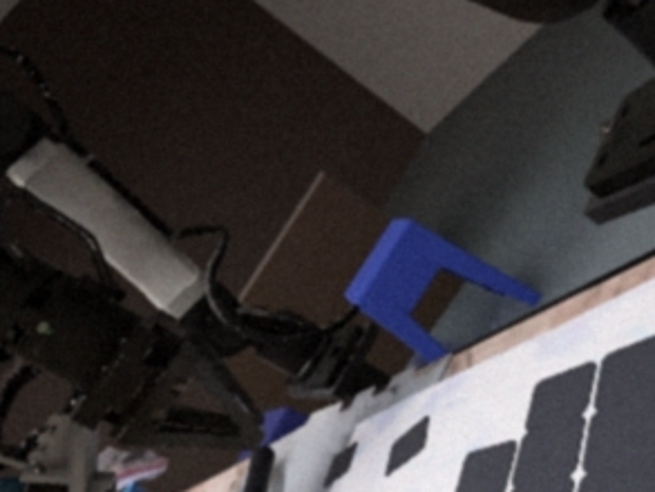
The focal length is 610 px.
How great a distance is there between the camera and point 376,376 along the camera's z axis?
26.57 inches

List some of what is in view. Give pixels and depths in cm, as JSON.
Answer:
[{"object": "blue stool", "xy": [410, 269], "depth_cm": 175.4}]

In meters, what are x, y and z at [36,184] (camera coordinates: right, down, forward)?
(-0.256, -0.049, 0.625)

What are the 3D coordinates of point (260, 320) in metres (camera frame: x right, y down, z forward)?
(-0.064, 0.080, 0.637)

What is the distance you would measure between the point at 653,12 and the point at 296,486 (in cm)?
42.0

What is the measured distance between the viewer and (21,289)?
37.8 centimetres

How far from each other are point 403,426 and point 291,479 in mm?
197

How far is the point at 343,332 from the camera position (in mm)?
638

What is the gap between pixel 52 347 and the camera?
0.38m

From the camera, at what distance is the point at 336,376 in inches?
22.96

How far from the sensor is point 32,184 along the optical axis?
0.62 m

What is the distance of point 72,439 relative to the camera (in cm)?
38.3

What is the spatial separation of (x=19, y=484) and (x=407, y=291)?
142.6 centimetres

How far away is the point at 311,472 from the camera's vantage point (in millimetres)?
476
